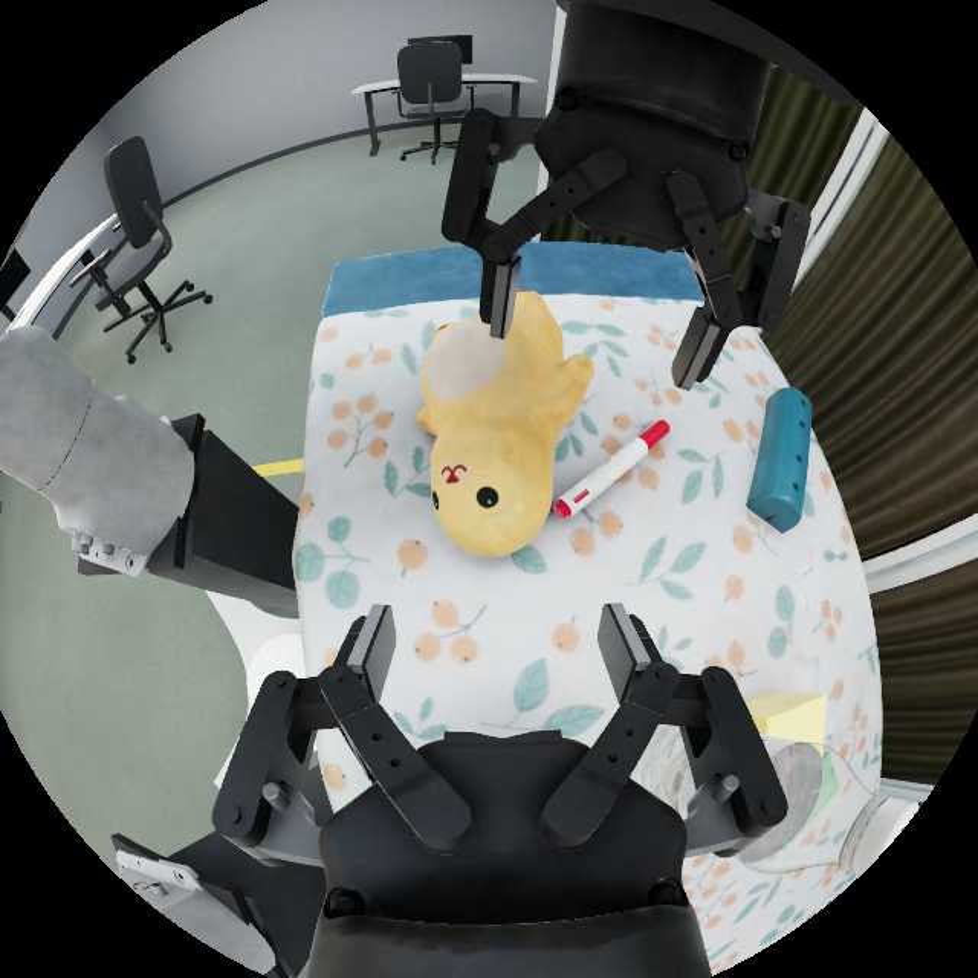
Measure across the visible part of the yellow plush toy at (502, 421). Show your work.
Real size ≈ 10.2 cm
Edge pixels: (423, 396), (557, 439)
Size in the image = sqrt((557 - 423)^2 + (439 - 396)^2) = 141 px
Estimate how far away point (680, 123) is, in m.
0.067
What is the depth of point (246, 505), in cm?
39.2
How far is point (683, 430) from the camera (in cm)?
32.9
